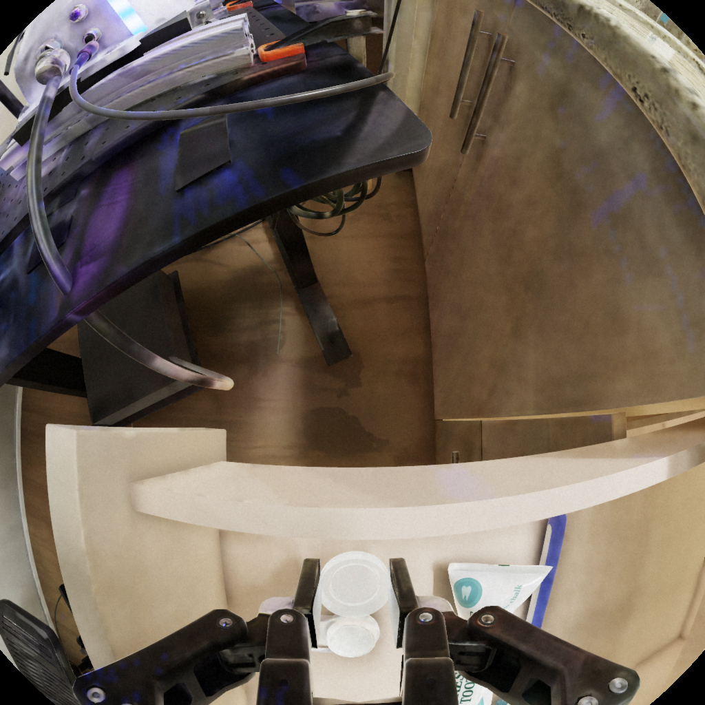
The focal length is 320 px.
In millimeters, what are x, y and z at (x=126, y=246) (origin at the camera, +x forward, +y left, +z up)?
(158, 143, 67)

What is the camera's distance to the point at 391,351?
0.87 metres

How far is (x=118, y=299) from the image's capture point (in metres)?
0.77

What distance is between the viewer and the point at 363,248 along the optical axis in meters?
0.94

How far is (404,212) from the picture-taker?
0.96m

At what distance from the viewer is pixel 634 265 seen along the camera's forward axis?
14.4 cm

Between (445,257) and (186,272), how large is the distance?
32.26 inches

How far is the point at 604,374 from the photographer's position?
0.598 feet

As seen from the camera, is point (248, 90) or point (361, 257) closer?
point (248, 90)

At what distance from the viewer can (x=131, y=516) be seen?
0.267ft

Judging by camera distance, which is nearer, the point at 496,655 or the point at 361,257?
the point at 496,655

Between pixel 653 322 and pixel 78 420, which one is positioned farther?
pixel 78 420

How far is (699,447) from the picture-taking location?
0.08 meters

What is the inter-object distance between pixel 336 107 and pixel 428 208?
632mm

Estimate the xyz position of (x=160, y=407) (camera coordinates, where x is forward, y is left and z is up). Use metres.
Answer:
(0.790, 0.554, -0.159)

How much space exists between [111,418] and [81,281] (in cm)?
81.0

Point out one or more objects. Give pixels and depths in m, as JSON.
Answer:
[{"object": "round cap", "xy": [343, 597], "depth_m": 0.113}, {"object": "cord", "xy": [209, 112], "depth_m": 0.133}]

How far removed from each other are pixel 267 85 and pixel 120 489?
285 millimetres
